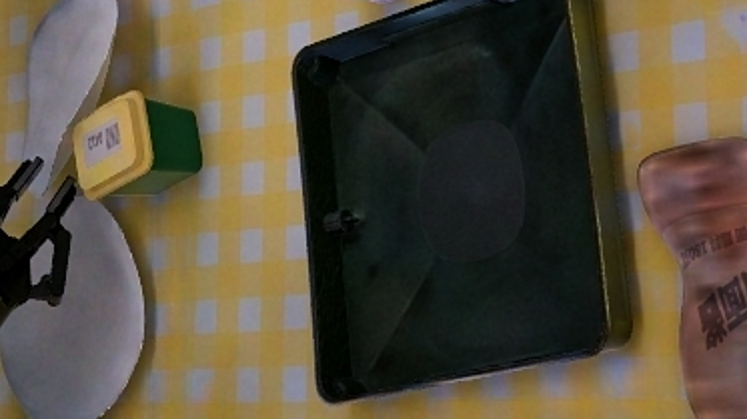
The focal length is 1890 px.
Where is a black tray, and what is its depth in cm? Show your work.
Position in the image: (415, 271)
Edges: (430, 2), (477, 378)
Apparent span = sqrt((477 - 430)**2 + (378 - 2)**2) = 379 px
Physical span ~ 27.5 cm
Distance = focal length * physical span / apparent span = 1890 * 27.5 / 379 = 137.1 cm
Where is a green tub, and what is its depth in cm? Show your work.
Position in the image: (171, 167)
Edges: (147, 196), (183, 108)
Apparent span = sqrt((183 - 147)**2 + (196 - 108)**2) = 95 px
Physical span ~ 8.3 cm
Distance = focal length * physical span / apparent span = 1890 * 8.3 / 95 = 165.1 cm
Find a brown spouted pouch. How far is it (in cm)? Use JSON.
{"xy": [735, 199], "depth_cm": 122.0}
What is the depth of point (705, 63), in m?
1.27
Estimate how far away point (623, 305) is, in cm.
127.2
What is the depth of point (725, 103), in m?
1.25
